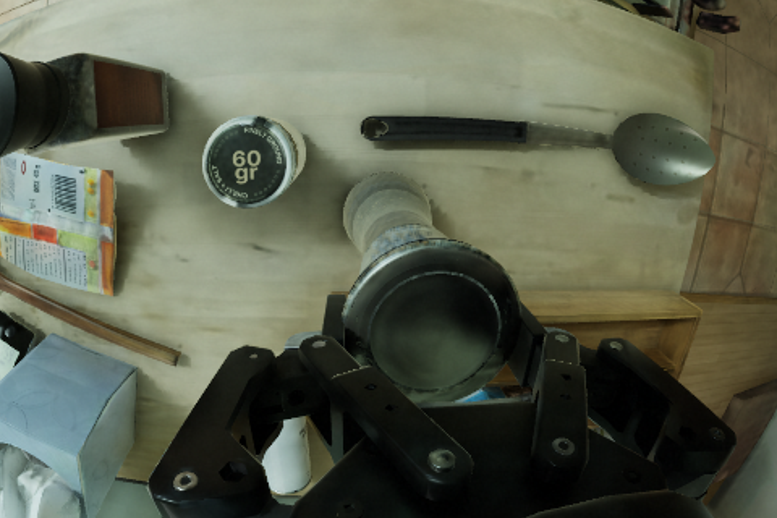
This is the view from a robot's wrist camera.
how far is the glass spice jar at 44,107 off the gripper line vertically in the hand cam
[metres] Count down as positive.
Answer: -0.098
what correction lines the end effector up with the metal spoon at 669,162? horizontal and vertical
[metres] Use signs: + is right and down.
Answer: 0.256, -0.068
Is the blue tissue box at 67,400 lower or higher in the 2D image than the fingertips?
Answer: lower
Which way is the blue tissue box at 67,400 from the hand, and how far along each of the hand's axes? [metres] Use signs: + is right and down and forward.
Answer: -0.273, 0.124, 0.080
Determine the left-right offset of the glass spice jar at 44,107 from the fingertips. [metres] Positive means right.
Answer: -0.171
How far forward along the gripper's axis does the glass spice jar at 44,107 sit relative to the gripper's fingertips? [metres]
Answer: 0.016
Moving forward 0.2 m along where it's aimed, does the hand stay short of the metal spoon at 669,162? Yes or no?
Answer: no
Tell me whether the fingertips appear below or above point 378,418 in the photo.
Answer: above
